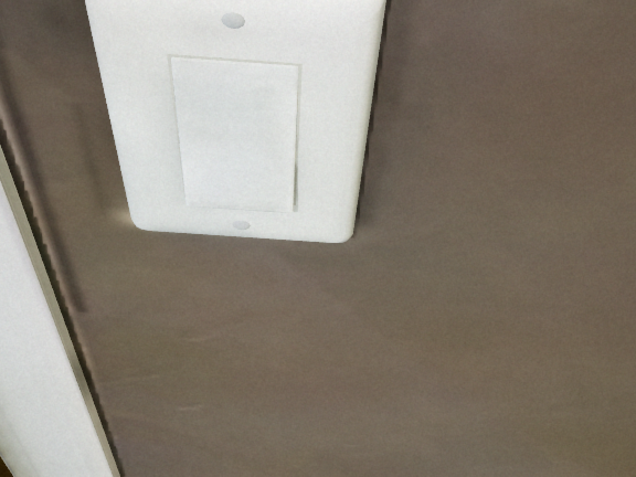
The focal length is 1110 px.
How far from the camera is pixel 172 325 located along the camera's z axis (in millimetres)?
424

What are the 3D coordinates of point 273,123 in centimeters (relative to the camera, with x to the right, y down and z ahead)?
(-1.2, -3.0, 29.0)

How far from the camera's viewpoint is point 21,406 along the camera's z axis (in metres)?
0.493

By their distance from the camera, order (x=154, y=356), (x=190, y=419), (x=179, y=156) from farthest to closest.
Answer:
1. (x=190, y=419)
2. (x=154, y=356)
3. (x=179, y=156)

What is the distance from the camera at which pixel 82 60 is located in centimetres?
28.3

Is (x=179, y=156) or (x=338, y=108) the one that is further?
(x=179, y=156)

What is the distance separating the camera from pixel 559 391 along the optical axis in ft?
1.549

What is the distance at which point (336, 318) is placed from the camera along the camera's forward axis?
414 mm

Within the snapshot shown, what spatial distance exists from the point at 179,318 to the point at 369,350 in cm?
7.7

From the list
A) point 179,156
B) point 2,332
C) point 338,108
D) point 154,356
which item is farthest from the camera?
point 154,356

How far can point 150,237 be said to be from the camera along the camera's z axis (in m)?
0.364

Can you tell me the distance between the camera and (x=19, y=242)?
352 mm

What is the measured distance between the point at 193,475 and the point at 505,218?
1.013 ft

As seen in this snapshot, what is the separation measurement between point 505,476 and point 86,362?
0.787ft

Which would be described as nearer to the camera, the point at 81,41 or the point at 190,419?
the point at 81,41

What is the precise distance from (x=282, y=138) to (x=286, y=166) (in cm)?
1.3

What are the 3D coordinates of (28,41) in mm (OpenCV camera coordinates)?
(-72, -49, 277)

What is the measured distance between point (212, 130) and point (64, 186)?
0.218 feet

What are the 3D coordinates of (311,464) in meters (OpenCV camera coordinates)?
(-0.003, 0.117, 0.571)

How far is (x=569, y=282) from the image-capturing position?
38.2 centimetres

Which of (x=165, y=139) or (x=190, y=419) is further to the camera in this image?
(x=190, y=419)

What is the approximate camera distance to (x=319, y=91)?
0.916ft

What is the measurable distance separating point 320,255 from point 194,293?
0.055 metres
